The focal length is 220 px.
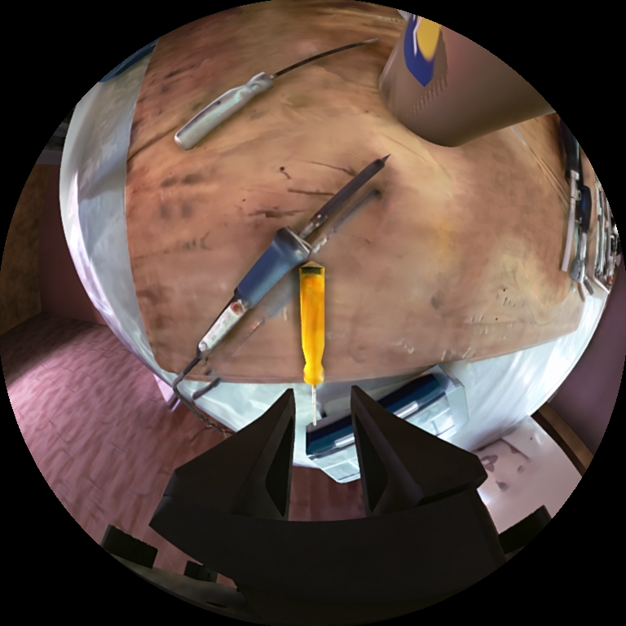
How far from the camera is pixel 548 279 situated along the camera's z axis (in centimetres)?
16.3

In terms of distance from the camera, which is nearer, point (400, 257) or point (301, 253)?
point (301, 253)

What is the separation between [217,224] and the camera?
150 millimetres

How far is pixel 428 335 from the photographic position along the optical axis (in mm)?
186

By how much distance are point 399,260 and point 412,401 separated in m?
0.147

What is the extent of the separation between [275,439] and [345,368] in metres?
0.142

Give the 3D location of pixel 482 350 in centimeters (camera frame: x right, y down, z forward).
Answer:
(19.4, 4.4, 19.5)

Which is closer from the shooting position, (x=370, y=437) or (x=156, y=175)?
(x=370, y=437)

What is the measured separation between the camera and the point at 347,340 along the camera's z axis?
0.186m

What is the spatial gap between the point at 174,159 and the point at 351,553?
0.239 meters

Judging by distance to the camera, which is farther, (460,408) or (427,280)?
(460,408)

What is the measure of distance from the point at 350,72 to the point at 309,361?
0.257 meters

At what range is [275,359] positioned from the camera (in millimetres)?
193

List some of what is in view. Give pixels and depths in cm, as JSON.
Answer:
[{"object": "soldering iron cord", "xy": [187, 403], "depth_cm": 22.3}, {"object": "yellow screwdriver", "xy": [315, 328], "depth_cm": 16.2}, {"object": "grey screwdriver", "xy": [207, 121], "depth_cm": 10.4}, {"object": "blue soldering iron", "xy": [278, 262], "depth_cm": 13.7}]

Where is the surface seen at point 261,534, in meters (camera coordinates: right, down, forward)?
(-0.009, 0.040, 0.024)

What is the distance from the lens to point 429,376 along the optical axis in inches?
8.54

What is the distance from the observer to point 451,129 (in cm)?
9.3

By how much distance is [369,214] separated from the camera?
0.490ft
